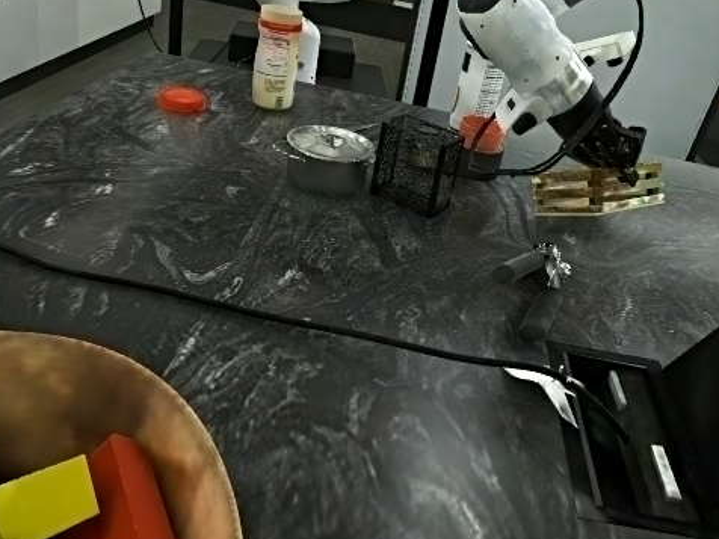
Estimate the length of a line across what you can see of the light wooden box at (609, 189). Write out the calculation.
Physical size ≈ 18.7 cm
Endpoints: (533, 196), (662, 185)
Apparent size = √((662 - 533)² + (196 - 185)²) = 129 px
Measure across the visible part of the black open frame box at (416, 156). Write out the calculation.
Physical size ≈ 12.5 cm
Endpoints: (404, 208), (426, 120)
Apparent size = √((426 - 404)² + (208 - 120)²) = 91 px
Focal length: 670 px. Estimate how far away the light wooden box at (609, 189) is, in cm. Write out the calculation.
Distance from the camera = focal length × physical size / apparent size = 670 × 18.7 / 129 = 97.1 cm
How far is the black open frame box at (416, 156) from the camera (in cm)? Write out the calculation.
Distance from the camera = focal length × physical size / apparent size = 670 × 12.5 / 91 = 92.0 cm
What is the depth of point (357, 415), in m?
0.563
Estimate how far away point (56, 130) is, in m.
0.937
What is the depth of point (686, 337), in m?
0.776
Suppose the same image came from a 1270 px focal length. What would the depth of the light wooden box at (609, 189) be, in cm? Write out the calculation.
Distance from the camera = focal length × physical size / apparent size = 1270 × 18.7 / 129 = 184.1 cm
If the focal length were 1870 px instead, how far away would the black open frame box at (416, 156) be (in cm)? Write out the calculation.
Distance from the camera = focal length × physical size / apparent size = 1870 × 12.5 / 91 = 256.9 cm
